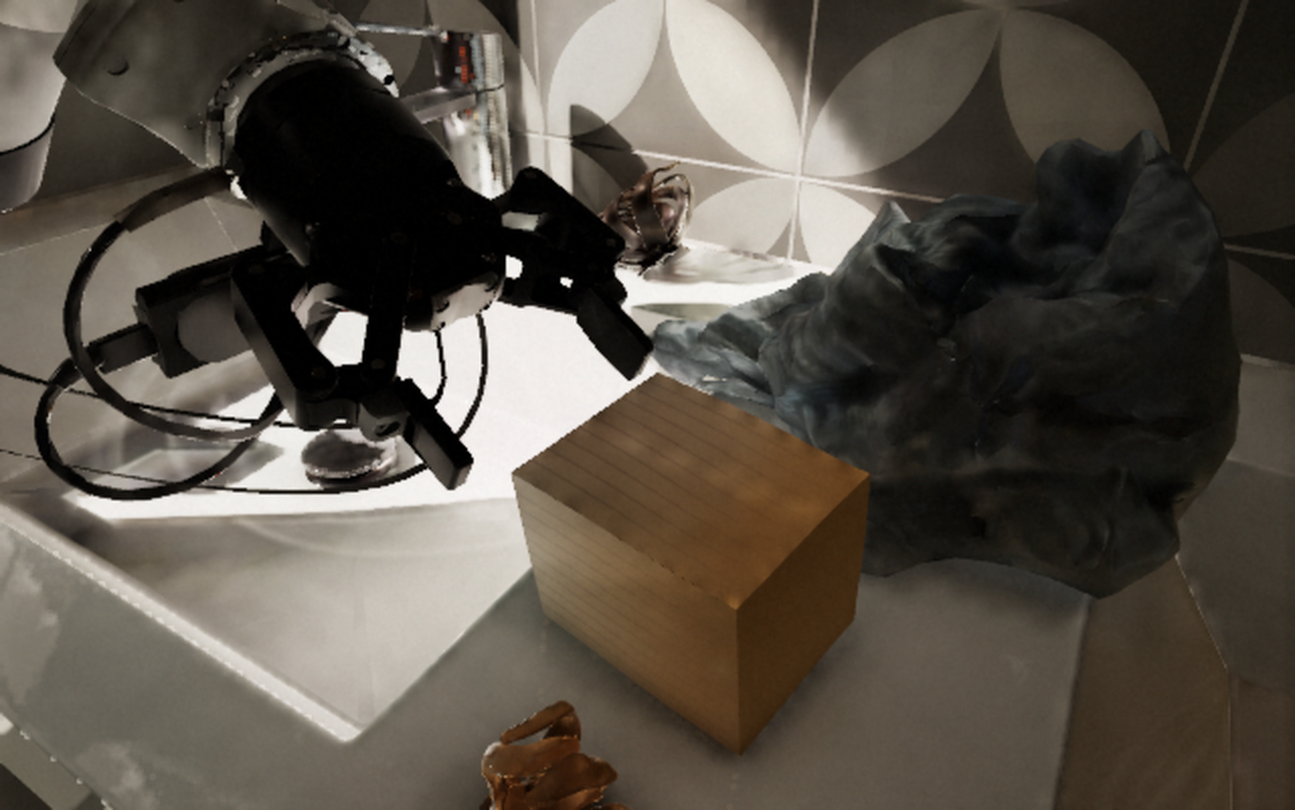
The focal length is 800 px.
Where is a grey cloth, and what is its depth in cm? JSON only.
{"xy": [1077, 397], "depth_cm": 30.4}
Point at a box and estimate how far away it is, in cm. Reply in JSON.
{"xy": [725, 559], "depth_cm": 22.2}
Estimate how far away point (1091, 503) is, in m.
0.299
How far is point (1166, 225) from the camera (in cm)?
27.4
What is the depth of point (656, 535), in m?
0.231
